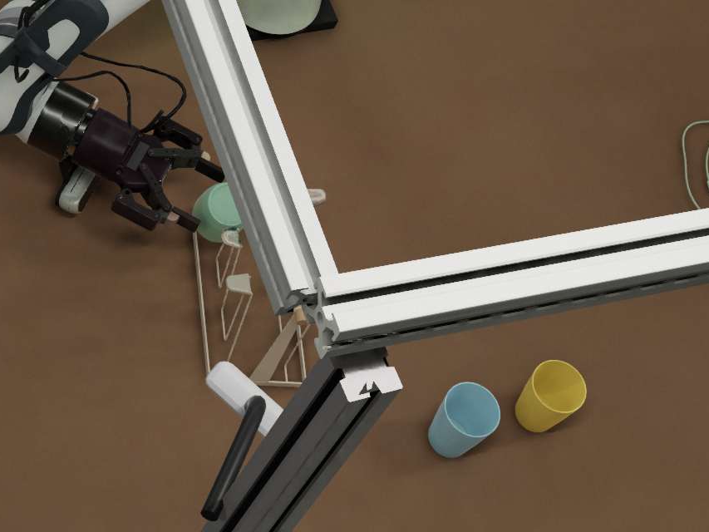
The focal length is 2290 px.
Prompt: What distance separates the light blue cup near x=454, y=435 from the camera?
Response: Somewhere near 2.77 m.

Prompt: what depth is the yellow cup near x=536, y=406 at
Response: Its depth is about 2.83 m.

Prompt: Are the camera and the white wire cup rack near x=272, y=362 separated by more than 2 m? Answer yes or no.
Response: yes

